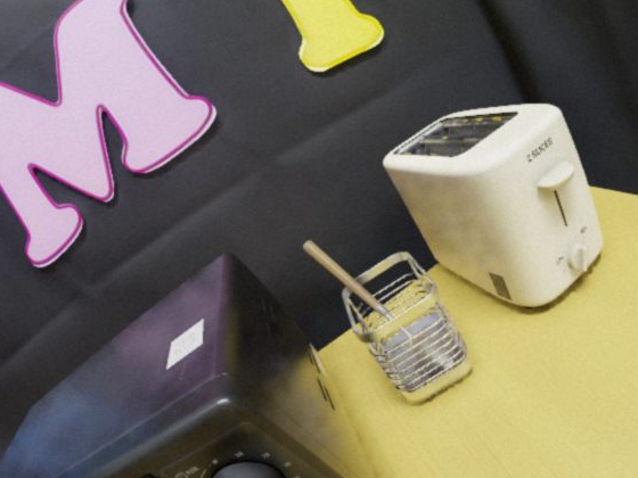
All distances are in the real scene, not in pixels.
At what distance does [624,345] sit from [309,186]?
0.477 metres

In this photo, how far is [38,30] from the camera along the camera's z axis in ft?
1.346

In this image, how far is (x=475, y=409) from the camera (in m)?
0.286

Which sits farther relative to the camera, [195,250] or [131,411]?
[195,250]

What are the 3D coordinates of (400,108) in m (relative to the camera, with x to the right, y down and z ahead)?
(0.141, -0.228, 0.637)

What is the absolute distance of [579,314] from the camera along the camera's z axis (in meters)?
0.293

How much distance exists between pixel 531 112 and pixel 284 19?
41.3 centimetres

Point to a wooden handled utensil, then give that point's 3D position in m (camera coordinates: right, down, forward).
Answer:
(370,299), at (0.049, 0.057, 0.360)

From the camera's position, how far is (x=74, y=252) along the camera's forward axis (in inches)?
19.51

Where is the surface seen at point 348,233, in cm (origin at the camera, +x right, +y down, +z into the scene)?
(4.8, -0.9, 64.2)

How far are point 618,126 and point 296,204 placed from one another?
28.50 inches

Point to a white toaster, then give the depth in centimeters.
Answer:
[497, 203], 28.6 centimeters

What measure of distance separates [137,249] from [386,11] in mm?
573

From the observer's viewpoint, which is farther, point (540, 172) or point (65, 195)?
point (65, 195)

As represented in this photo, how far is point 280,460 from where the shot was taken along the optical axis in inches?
6.38

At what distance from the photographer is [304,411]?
20.9 cm

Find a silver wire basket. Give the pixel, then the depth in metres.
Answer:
[405,364], 0.375 metres

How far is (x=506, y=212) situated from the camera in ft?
0.941

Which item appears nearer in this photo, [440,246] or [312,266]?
[440,246]

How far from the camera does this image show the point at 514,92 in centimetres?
73.3
